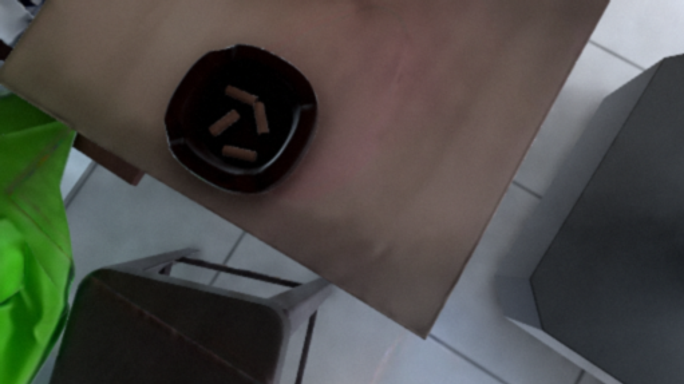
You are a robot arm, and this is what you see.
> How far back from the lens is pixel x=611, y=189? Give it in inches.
31.1
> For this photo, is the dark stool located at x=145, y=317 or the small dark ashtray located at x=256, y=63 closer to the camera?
small dark ashtray
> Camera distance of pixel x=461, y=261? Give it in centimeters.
32.1
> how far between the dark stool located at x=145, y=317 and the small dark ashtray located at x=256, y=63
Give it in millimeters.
436
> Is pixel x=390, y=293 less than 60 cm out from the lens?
yes
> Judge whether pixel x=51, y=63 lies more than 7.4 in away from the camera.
yes
